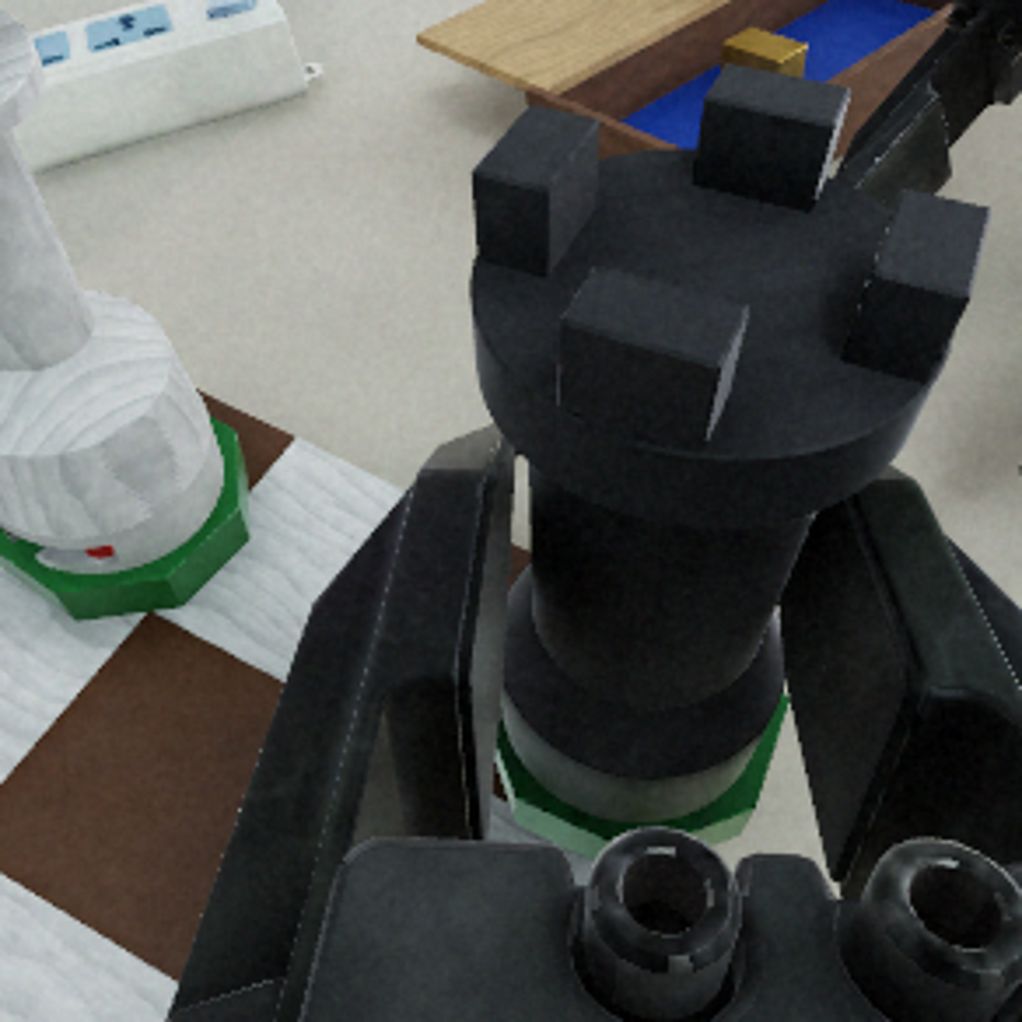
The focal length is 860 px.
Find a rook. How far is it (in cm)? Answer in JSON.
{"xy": [649, 341], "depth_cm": 5.5}
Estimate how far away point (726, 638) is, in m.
0.092
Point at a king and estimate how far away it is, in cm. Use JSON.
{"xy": [54, 428], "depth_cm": 12.7}
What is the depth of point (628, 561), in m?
0.080
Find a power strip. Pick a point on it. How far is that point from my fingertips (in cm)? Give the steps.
Where the fingertips would meet: at (658, 429), depth ~ 10.7 cm
Power strip: at (239, 71), depth ~ 35.2 cm
Ahead = object depth - fingertip depth = 35.2 - 10.7 = 24.5 cm
Right of the fingertips ~ -13.5 cm
Down from the fingertips ~ -17.7 cm
Total distance = sqrt(ahead**2 + right**2 + down**2) = sqrt(24.5**2 + (-13.5)**2 + (-17.7)**2) = 33.1 cm
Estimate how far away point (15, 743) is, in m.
0.148
